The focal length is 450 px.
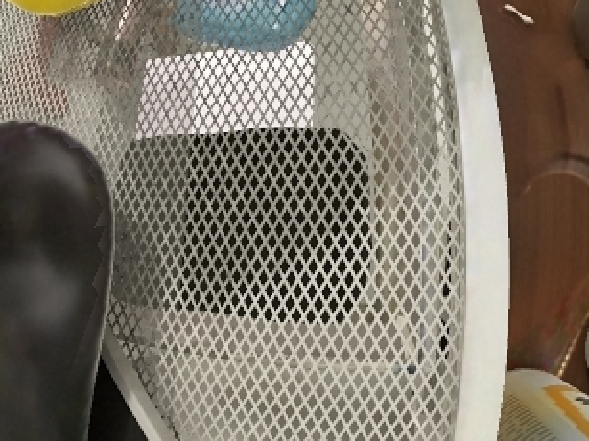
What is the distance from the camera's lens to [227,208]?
0.234m

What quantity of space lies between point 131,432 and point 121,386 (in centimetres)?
1.6

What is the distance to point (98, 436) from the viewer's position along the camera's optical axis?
128 mm

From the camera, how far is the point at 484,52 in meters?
0.125

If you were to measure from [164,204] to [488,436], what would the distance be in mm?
126

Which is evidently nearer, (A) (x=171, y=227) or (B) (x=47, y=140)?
(B) (x=47, y=140)

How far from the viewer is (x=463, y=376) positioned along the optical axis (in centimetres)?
11.5

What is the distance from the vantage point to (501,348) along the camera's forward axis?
0.114 meters

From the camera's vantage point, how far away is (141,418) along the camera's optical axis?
124 millimetres

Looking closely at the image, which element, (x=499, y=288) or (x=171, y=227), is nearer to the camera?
(x=499, y=288)

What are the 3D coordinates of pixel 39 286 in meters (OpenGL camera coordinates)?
(-0.069, -0.021, -0.109)

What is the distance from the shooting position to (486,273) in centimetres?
11.8

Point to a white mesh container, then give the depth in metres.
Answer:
(119, 73), 0.159 metres

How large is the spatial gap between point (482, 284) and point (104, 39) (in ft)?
0.551

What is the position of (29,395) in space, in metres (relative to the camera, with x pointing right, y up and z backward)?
(-0.068, -0.051, -0.101)

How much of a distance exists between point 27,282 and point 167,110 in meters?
0.078

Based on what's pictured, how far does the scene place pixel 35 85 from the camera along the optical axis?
0.559 feet
